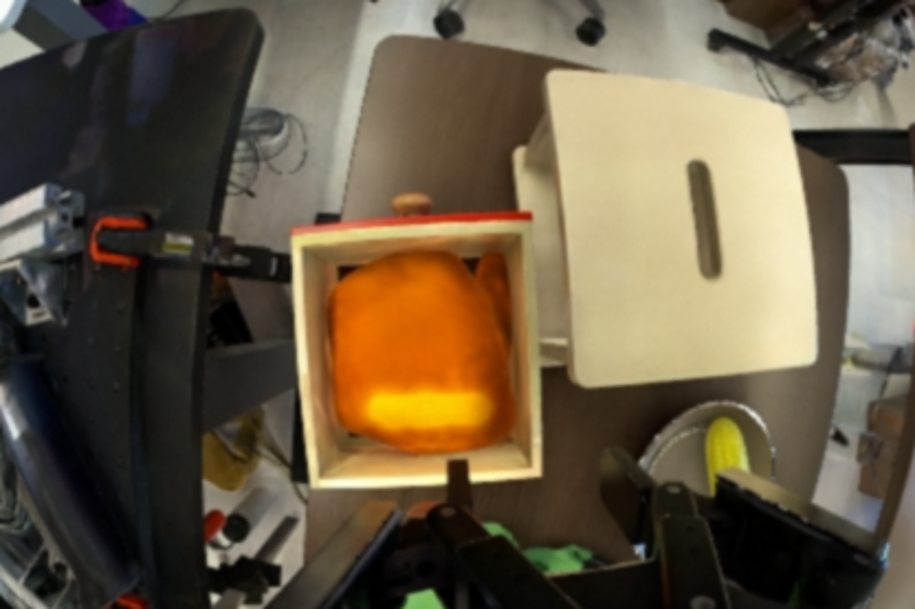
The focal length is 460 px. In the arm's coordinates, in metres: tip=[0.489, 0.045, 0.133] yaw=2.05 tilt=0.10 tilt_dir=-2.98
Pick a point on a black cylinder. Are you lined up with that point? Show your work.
Black cylinder: at (27, 429)
Going straight down, the gripper lands at: (502, 424)
Error right in the image ≈ -0.295 m
Error up in the image ≈ 0.007 m
Image right, in the arm's axes = (cos(yaw), sin(yaw)) = (cos(2.05), sin(2.05)) = (-0.461, 0.887)
Image up, in the arm's axes = (-sin(yaw), cos(yaw)) = (-0.887, -0.461)
Move = error right × image right + error up × image up = -0.295 × (-0.461, 0.887) + 0.007 × (-0.887, -0.461) = (0.130, -0.265) m
New position = tip + move = (0.489, 0.045) + (0.130, -0.265) = (0.619, -0.220) m
Length of the move = √(0.130² + (-0.265)²) = 0.295 m
Lined up (within 0.02 m)? 0.295 ≥ 0.02, so no
